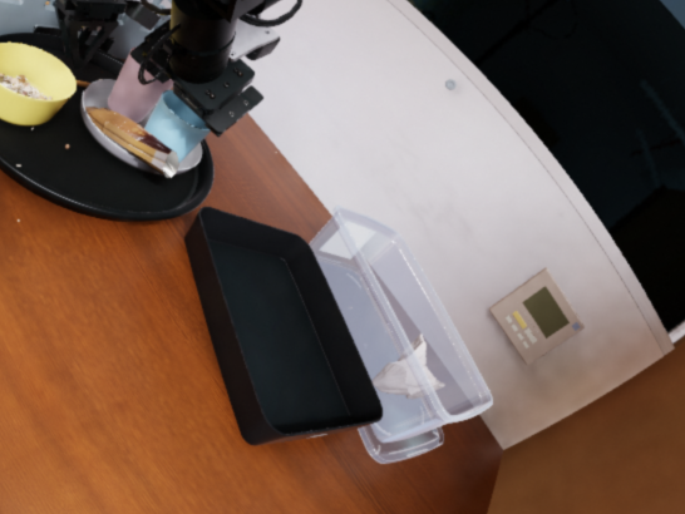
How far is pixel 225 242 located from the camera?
547 millimetres

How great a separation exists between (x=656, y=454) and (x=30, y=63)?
908 mm

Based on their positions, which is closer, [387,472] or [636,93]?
[387,472]

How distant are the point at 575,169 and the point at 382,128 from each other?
1.163 ft

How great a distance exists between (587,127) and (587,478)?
56.7 cm

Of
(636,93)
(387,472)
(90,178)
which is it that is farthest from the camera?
(636,93)

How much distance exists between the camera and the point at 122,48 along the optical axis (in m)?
0.645

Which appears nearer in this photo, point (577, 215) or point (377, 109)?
point (577, 215)

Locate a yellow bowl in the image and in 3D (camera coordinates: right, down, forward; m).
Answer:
[8, 107], at (-0.332, -0.163, 0.362)

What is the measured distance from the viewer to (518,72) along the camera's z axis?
0.745 metres

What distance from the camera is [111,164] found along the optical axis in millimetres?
475

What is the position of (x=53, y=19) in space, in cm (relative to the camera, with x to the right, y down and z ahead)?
(-39.1, -34.7, 49.5)

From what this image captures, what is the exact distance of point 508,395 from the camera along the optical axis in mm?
791

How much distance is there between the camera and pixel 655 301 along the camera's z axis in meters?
0.708

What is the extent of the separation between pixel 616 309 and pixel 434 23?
23.79 inches

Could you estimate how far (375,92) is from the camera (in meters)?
0.800

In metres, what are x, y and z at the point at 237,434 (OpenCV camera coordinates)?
(-0.092, 0.159, 0.382)

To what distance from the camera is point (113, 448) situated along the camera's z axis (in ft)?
0.929

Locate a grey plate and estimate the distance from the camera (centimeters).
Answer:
[92,97], 51.9 centimeters

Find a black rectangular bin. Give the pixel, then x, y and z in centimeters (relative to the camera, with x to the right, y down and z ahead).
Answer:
(299, 336), at (-5.1, 9.5, 54.2)
